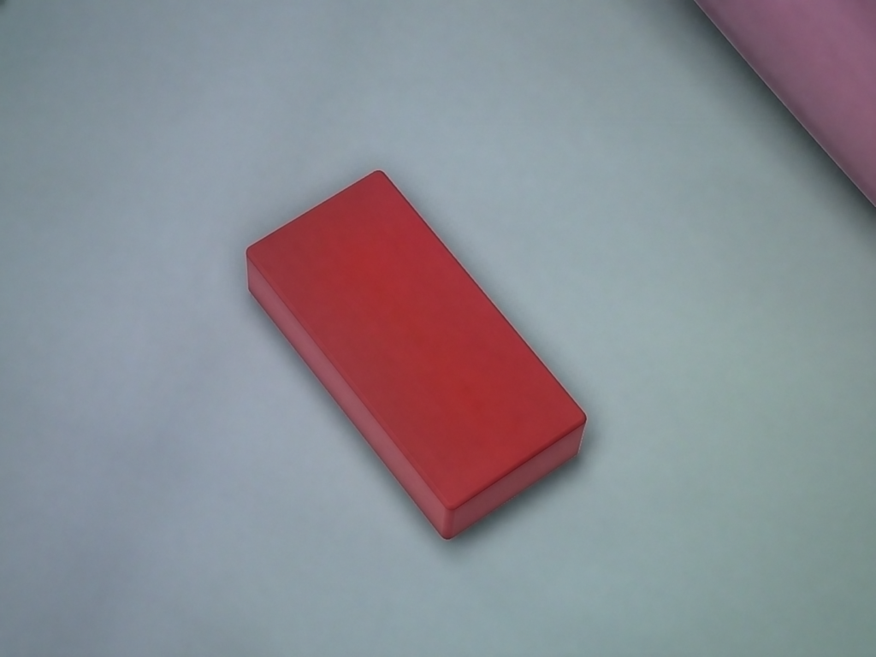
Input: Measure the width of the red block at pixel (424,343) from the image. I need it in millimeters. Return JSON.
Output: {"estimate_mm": 31}
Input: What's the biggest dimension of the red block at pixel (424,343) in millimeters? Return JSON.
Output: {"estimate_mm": 61}
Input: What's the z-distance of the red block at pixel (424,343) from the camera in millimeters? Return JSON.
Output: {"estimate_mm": 373}
